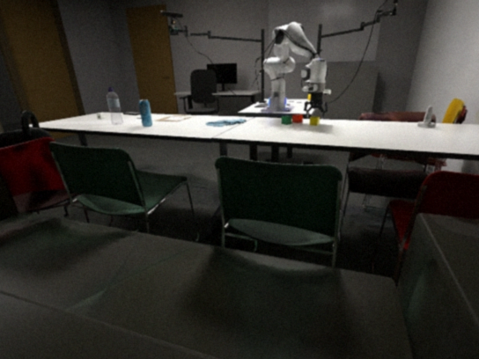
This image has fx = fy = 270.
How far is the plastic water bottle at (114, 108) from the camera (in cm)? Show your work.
Real span: about 24.2 cm
Endpoints: (110, 87), (117, 124)
Span in the image = sqrt((117 - 110)^2 + (124 - 87)^2) = 38 px
Depth = focal length * real span / span in the image = 270 * 24.2 / 38 = 171.9 cm
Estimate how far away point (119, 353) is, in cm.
42.8
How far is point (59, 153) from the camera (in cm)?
129.4
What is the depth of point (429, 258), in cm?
68.5
